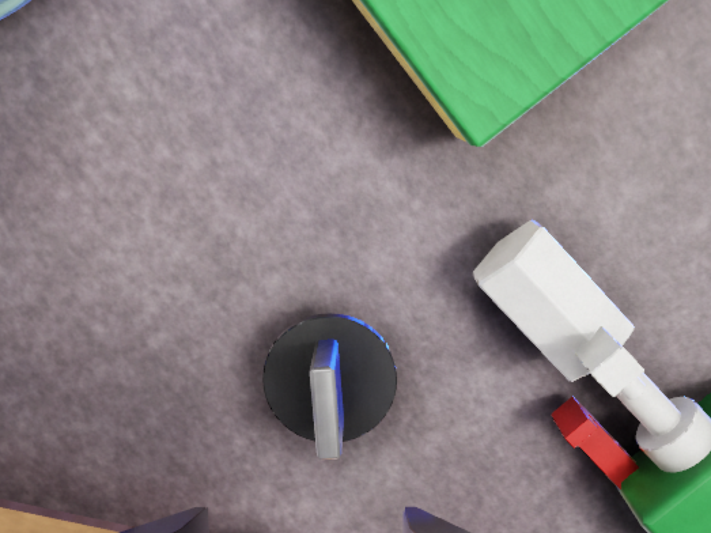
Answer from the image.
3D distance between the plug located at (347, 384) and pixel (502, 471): 4.8 centimeters.
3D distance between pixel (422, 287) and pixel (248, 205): 4.4 centimeters.
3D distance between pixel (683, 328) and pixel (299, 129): 10.1 centimeters.
